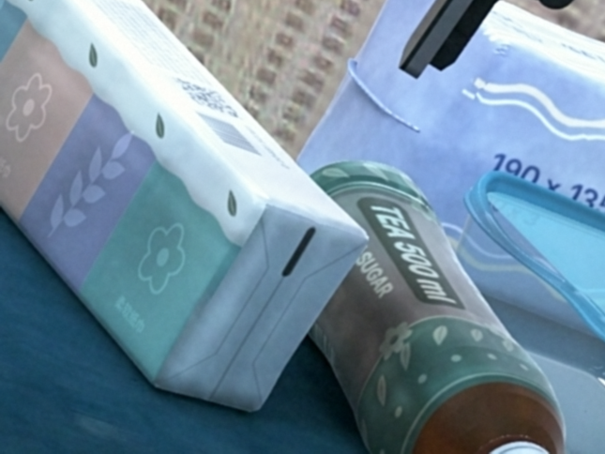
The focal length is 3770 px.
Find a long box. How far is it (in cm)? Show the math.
Position in the image: (93, 131)
Opposite edges: (31, 241), (208, 71)
Apparent span = √((208 − 31)² + (241 − 71)²) = 245 px
True span ≈ 8.6 cm
Depth = focal length × true span / apparent span = 3770 × 8.6 / 245 = 132.3 cm
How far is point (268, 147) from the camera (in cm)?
126.5
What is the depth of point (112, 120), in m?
1.271
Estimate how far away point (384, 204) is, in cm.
135.2
